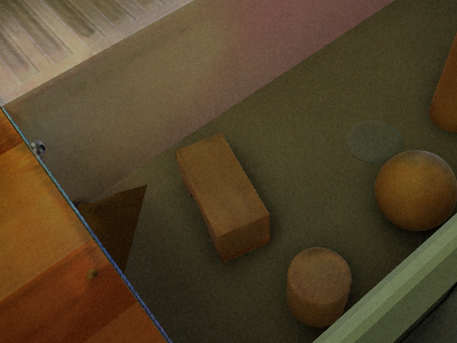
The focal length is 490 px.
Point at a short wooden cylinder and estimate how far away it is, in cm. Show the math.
Pixel: (319, 276)
Edge pixels: (317, 327), (321, 247)
Span in the image = sqrt((321 - 317)^2 + (327 - 247)^2) = 80 px
Actual span ≈ 4.0 cm
Depth = focal length * actual span / span in the image = 490 * 4.0 / 80 = 24.5 cm
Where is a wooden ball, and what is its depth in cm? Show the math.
Pixel: (406, 198)
Edge pixels: (416, 150), (416, 230)
Span in the image = 230 - 150 = 80 px
Actual span ≈ 4.1 cm
Depth = focal length * actual span / span in the image = 490 * 4.1 / 80 = 25.1 cm
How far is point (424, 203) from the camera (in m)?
0.24
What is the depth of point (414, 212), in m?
0.24
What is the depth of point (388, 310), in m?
0.15
